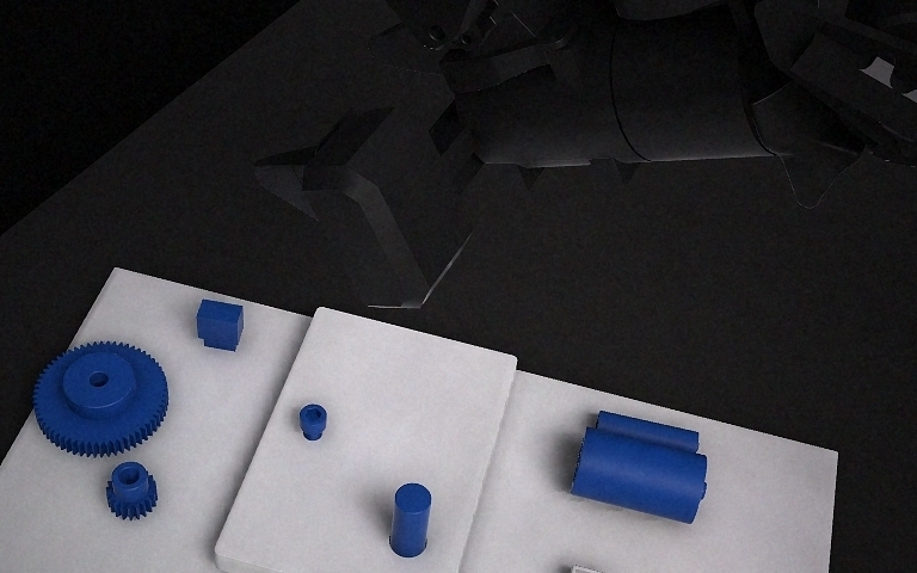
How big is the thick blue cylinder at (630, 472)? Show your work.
Actual size ~ 6.0 cm
Endpoints: (577, 460), (705, 491)
Size in pixels = sqrt((705 - 577)**2 + (491 - 460)**2) = 132 px
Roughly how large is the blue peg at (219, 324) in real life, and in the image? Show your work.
Actual size ~ 2.3 cm
Endpoints: (197, 321), (243, 329)
Size in pixels = sqrt((243 - 197)**2 + (329 - 321)**2) = 47 px
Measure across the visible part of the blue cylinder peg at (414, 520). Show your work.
Actual size ~ 1.6 cm
Endpoints: (392, 518), (428, 522)
Size in pixels = sqrt((428 - 392)**2 + (522 - 518)**2) = 36 px
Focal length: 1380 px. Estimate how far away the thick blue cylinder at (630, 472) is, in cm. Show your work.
Distance = focal length * actual size / size in pixels = 1380 * 6.0 / 132 = 62.7 cm
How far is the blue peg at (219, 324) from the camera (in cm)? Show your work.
Distance = focal length * actual size / size in pixels = 1380 * 2.3 / 47 = 67.5 cm
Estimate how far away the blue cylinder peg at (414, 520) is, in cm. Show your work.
Distance = focal length * actual size / size in pixels = 1380 * 1.6 / 36 = 61.3 cm
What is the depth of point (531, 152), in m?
0.49
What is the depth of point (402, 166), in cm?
45.9
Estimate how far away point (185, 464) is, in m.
0.65
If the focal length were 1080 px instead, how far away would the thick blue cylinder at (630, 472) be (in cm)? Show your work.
Distance = focal length * actual size / size in pixels = 1080 * 6.0 / 132 = 49.1 cm
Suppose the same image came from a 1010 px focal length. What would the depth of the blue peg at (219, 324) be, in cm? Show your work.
Distance = focal length * actual size / size in pixels = 1010 * 2.3 / 47 = 49.4 cm
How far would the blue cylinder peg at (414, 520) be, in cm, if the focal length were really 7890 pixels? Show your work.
Distance = focal length * actual size / size in pixels = 7890 * 1.6 / 36 = 350.7 cm
